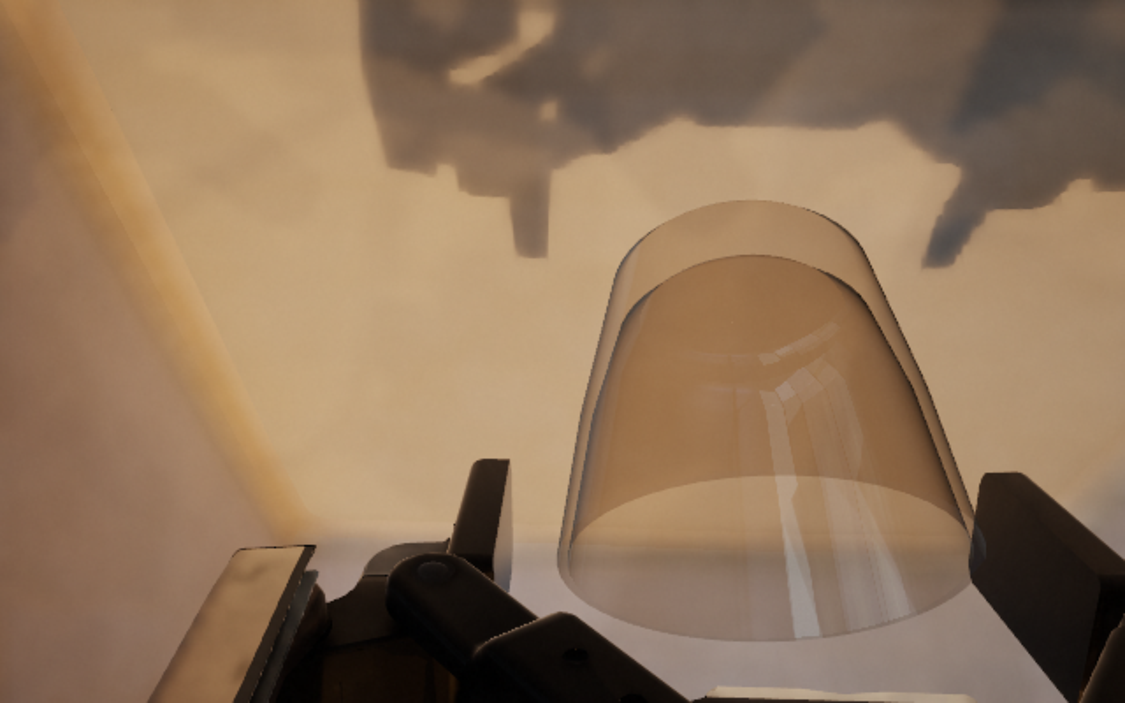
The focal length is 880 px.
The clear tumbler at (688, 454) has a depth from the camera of 6 inches.
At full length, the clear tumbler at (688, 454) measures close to 4 inches.
